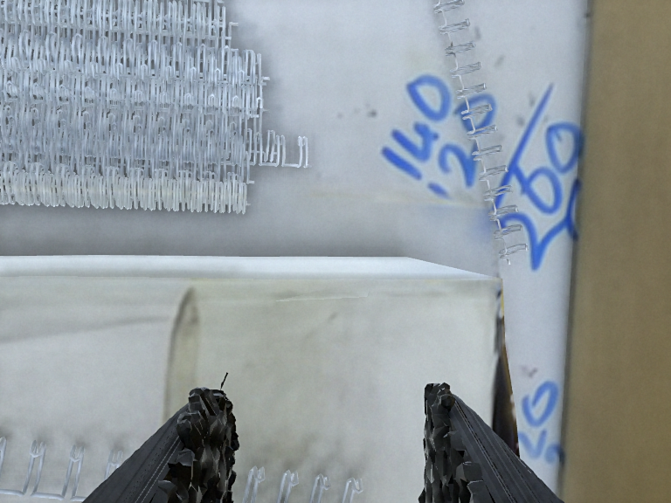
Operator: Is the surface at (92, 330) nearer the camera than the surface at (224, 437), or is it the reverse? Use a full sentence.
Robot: The nearer to the camera, of the surface at (92, 330) and the surface at (224, 437), is the surface at (224, 437).
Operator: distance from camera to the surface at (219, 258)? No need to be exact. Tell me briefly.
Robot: The depth of the surface at (219, 258) is 24 centimeters.
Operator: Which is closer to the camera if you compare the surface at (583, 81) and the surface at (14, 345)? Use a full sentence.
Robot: Between the surface at (14, 345) and the surface at (583, 81), the nearer to the camera turns out to be the surface at (14, 345).
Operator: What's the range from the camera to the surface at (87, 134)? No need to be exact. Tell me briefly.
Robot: The camera depth at the surface at (87, 134) is 24 centimeters.
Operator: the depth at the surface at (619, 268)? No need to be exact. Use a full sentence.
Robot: Measured from the camera, the surface at (619, 268) is 25 centimeters away.
